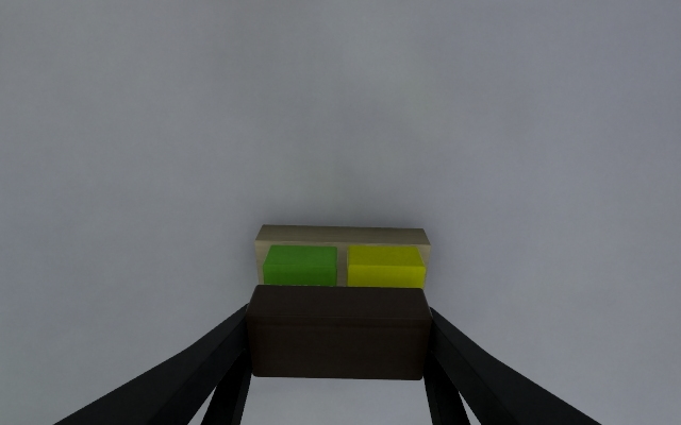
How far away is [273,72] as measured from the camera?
12.0cm

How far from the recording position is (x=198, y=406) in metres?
0.070

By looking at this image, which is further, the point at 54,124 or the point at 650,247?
the point at 650,247

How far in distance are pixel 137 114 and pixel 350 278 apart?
10.4cm

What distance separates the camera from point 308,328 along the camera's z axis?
0.100 meters

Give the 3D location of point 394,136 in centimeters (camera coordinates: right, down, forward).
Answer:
(2.1, -3.0, 13.0)

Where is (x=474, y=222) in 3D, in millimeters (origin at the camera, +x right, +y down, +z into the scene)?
(60, 5, 145)

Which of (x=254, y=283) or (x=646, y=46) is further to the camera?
(x=254, y=283)

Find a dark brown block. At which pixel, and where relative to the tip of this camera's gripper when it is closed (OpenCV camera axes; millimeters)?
(291, 327), offset (-15, -2, -14)

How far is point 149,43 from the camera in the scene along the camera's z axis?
116 millimetres

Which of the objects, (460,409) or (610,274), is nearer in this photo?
(460,409)

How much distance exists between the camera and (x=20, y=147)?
0.438 ft

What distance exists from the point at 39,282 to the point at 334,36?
183 mm

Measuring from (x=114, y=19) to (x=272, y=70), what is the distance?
56mm

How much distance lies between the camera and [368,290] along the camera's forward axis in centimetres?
10.8

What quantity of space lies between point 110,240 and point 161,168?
0.048m

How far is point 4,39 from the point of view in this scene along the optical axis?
4.59 inches

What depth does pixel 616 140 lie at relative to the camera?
0.129m
